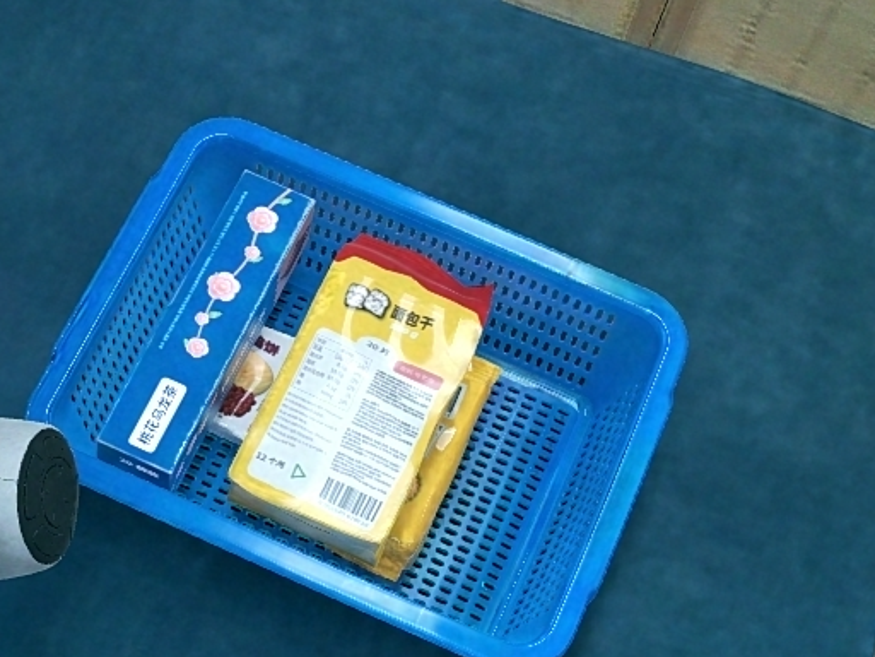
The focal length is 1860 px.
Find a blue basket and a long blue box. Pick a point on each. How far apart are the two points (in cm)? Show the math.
Blue basket: pixel (646, 331), depth ≈ 116.5 cm
Long blue box: pixel (223, 286), depth ≈ 115.0 cm
Difference across the image ≈ 26.6 cm
Depth difference = 116.5 - 115.0 = 1.5 cm
Straight-line distance = √(difference across the image² + depth difference²) = √(26.6² + 1.5²) = 26.6 cm
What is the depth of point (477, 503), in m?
1.20
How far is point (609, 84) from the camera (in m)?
1.35
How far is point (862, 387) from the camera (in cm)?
126.6
